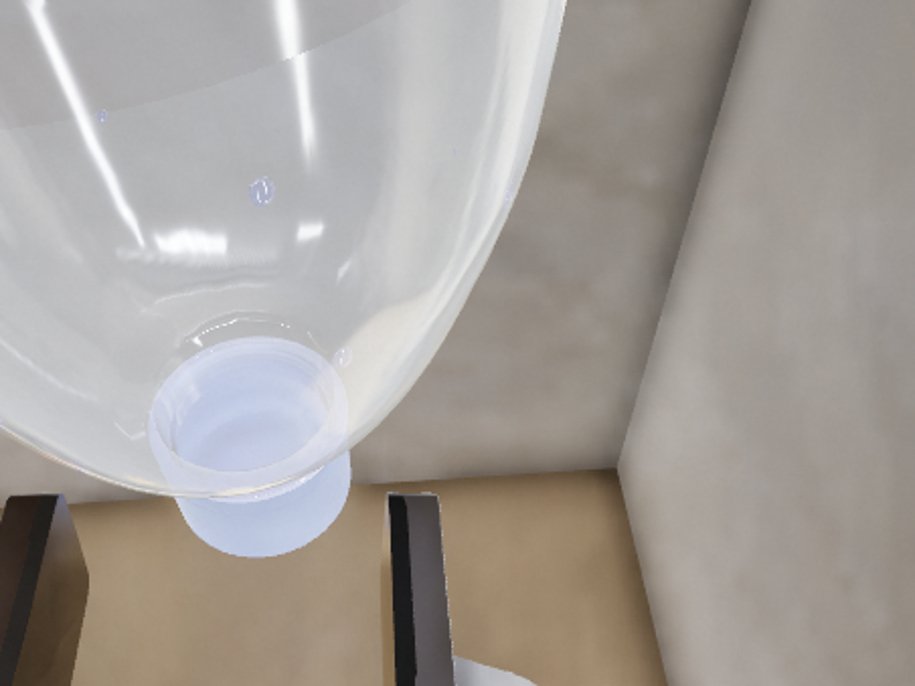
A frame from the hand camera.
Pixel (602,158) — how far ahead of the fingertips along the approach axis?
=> Pixel (602,158) is 5.4 centimetres ahead.
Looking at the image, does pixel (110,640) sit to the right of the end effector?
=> No
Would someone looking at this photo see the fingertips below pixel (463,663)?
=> No.
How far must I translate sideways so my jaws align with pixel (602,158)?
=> Around 5.9 centimetres to the right.
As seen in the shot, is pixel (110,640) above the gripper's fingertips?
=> No.
